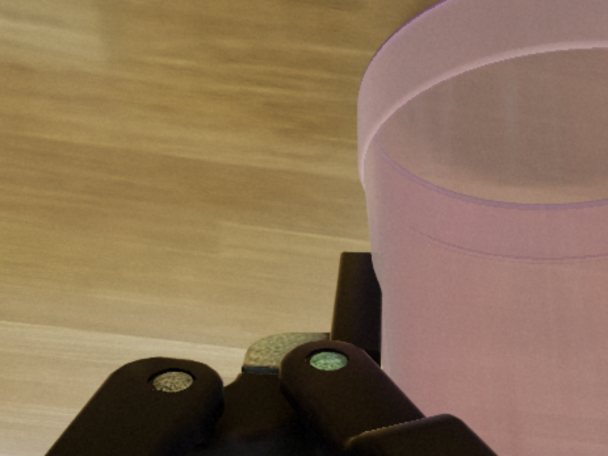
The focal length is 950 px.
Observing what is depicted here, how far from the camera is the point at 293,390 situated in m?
0.113

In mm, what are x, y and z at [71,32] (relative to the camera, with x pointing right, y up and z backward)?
(-42, 36, -176)

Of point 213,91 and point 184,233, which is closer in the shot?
point 213,91

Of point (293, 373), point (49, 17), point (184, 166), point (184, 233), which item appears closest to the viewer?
point (293, 373)

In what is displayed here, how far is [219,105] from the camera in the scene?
0.628 ft

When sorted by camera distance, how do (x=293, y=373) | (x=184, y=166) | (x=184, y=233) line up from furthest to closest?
(x=184, y=233) > (x=184, y=166) > (x=293, y=373)

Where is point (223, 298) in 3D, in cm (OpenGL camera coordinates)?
(-2.3, -2.0, -27.2)

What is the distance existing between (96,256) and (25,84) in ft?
0.241

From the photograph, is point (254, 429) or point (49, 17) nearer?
point (254, 429)

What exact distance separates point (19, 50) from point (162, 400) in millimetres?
98

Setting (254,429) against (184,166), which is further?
(184,166)

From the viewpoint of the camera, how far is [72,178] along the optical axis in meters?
0.222

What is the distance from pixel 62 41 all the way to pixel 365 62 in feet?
0.185

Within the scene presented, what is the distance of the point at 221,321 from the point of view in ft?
0.938

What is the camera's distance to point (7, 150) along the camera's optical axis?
0.703 feet

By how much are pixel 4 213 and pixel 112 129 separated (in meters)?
0.053

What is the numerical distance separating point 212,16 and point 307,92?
0.085 ft

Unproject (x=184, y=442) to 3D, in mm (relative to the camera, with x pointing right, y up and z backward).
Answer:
(-13, -24, -107)

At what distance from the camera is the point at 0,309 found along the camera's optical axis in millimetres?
293

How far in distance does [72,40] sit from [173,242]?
3.05 inches

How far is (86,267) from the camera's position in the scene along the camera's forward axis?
0.262 meters

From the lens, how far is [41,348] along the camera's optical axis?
0.319 m

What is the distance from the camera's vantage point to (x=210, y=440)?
0.115 meters
